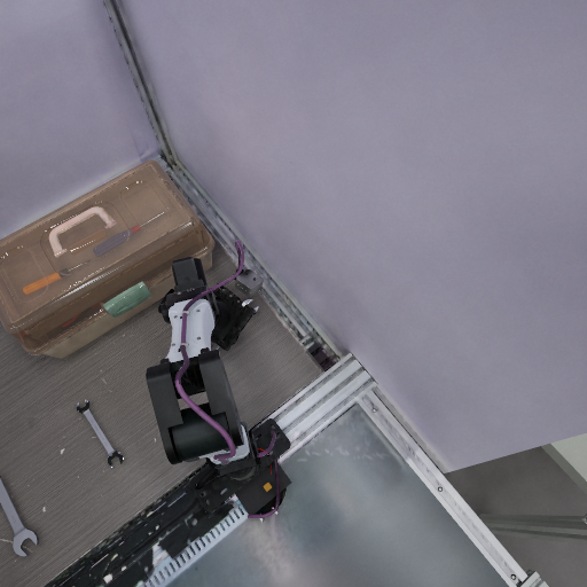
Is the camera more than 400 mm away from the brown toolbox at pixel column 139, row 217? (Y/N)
Y
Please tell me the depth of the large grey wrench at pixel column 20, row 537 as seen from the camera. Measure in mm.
around 914 mm
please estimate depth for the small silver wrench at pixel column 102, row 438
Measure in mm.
around 987 mm
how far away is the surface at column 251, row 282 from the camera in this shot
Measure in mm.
around 951 mm
